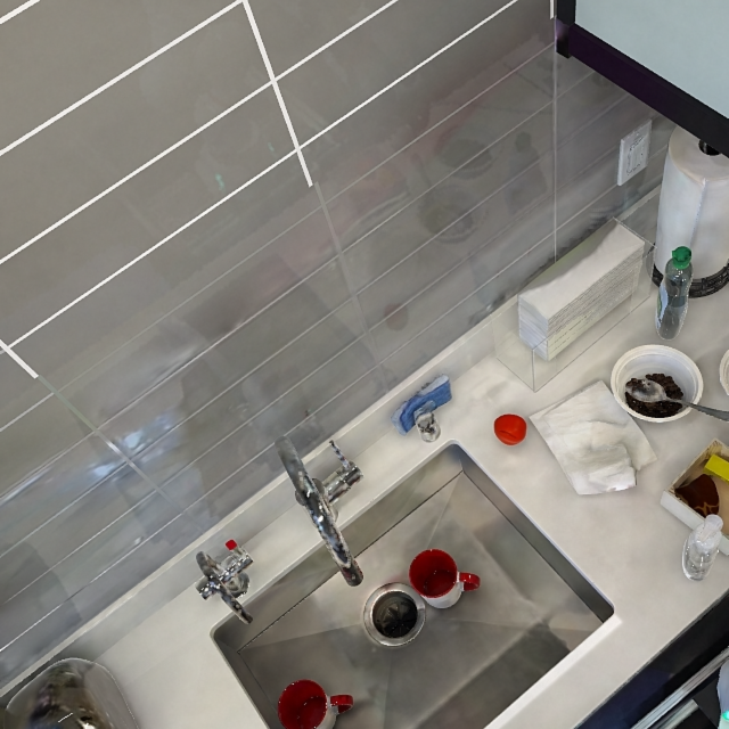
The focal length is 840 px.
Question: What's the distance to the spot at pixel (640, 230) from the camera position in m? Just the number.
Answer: 1.70

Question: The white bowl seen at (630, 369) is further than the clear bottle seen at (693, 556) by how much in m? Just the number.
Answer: 0.25

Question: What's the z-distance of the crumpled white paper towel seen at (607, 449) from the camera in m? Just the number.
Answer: 1.48

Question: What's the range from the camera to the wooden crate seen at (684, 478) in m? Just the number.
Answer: 1.43

